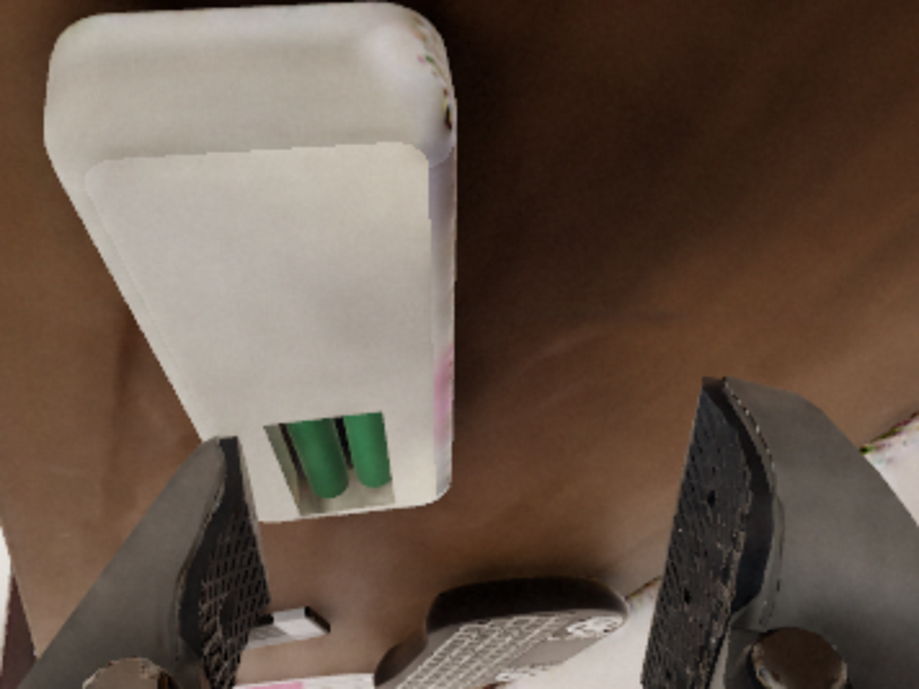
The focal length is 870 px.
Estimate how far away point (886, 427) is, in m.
0.283
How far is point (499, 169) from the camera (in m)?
0.150
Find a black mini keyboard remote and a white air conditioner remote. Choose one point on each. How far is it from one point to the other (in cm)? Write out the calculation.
Black mini keyboard remote: at (540, 615), depth: about 35.6 cm
White air conditioner remote: at (236, 197), depth: about 11.7 cm
Gap in the image plane: about 12.2 cm
Depth gap = 35.6 - 11.7 = 23.9 cm
Total distance = sqrt(gap in the image plane^2 + depth gap^2) = sqrt(12.2^2 + 23.9^2) = 26.8 cm
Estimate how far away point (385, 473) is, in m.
0.212
